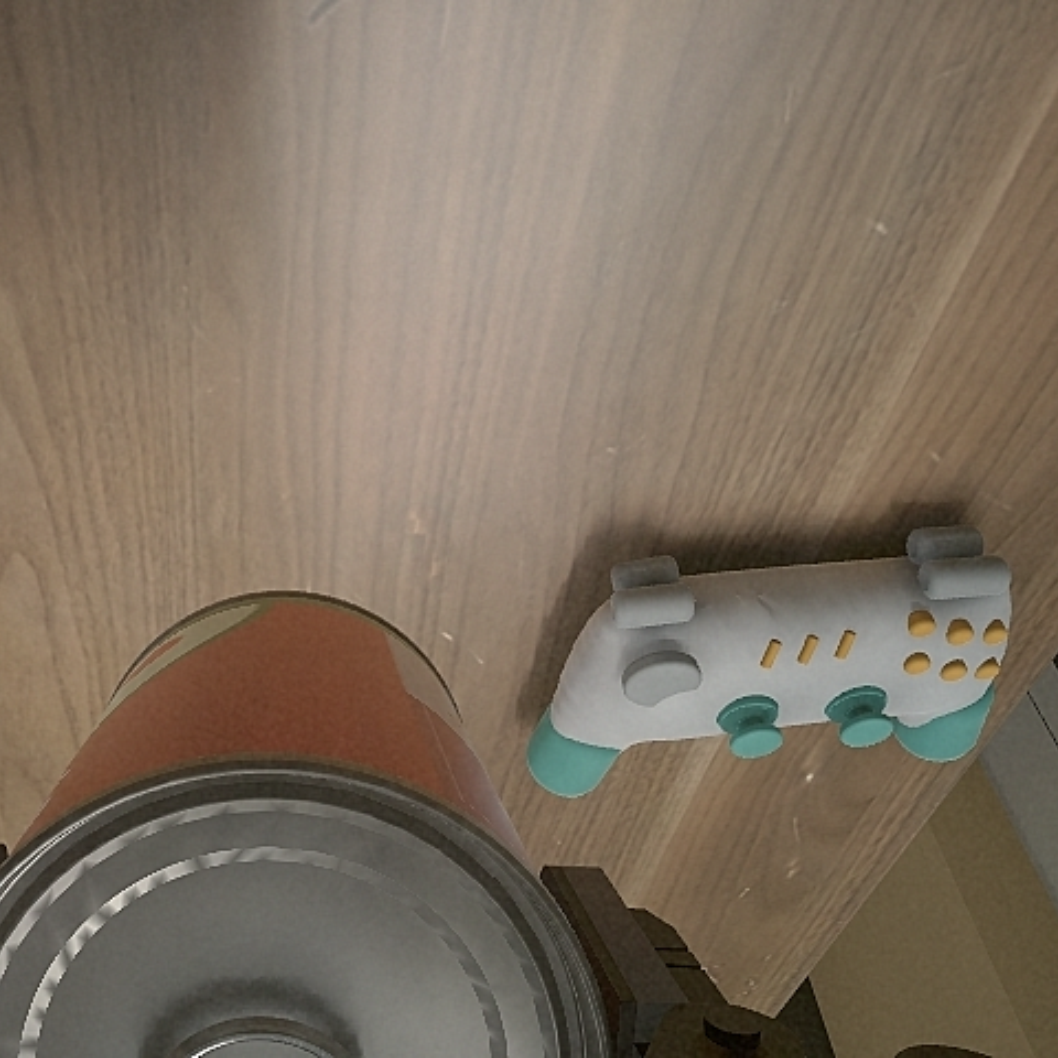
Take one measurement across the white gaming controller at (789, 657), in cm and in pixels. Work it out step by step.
Actual size ≈ 13.5 cm
Edge pixels: (560, 680), (1007, 637)
Apparent size = √((1007 - 560)² + (680 - 637)²) = 449 px
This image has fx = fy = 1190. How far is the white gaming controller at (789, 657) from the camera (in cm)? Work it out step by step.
Depth = focal length · actual size / apparent size = 1190 · 13.5 / 449 = 35.8 cm
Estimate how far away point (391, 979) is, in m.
0.114
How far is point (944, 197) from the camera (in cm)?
30.0
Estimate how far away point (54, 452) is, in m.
0.347
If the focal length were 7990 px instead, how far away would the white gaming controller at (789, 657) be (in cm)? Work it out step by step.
Depth = focal length · actual size / apparent size = 7990 · 13.5 / 449 = 240.2 cm
